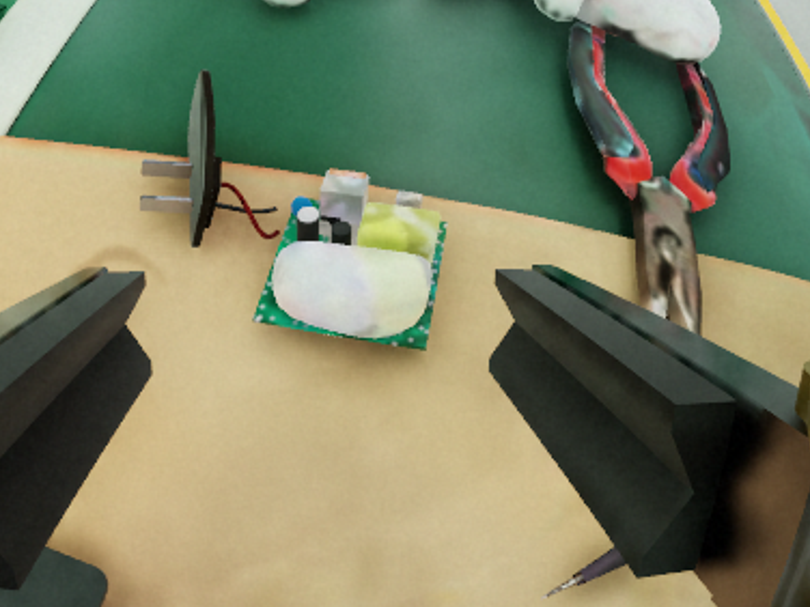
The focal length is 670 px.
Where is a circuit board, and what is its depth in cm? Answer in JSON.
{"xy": [322, 267], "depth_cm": 16.3}
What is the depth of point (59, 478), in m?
0.076
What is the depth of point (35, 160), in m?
0.206
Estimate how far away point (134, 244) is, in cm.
19.1
